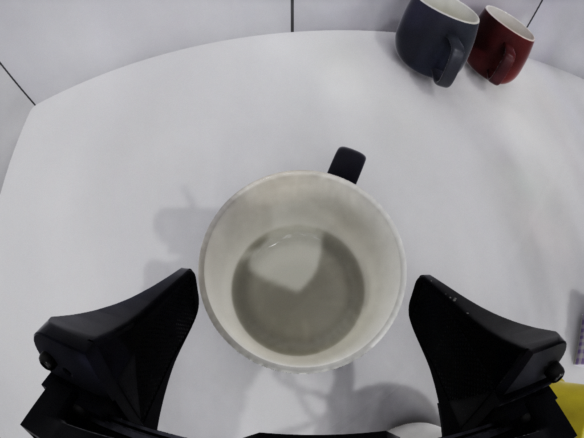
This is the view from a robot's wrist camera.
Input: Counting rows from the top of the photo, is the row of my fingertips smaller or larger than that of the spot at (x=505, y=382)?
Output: The row number is smaller for the fingertips.
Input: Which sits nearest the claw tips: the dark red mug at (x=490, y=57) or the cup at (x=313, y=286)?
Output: The cup.
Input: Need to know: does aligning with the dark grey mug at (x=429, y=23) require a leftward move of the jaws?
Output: Nope
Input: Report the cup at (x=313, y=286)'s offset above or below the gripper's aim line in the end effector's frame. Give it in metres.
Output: The TCP, moving up or down in the tool frame to center on the cup at (x=313, y=286), needs to go 0.034 m down.
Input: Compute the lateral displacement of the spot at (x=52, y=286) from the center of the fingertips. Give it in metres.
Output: 0.224 m left to line up with the spot at (x=52, y=286).
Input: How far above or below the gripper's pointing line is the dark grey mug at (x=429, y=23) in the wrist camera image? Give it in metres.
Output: The dark grey mug at (x=429, y=23) is 0.185 m up.
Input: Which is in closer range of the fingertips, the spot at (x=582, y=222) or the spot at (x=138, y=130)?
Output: The spot at (x=138, y=130) is closer.
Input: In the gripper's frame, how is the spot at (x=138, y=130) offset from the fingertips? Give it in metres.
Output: The fingertips will meet the spot at (x=138, y=130) after a gripper-frame move of 0.166 m left, 0.072 m up and 0.150 m forward.
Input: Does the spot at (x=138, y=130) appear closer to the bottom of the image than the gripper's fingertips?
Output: Nope.
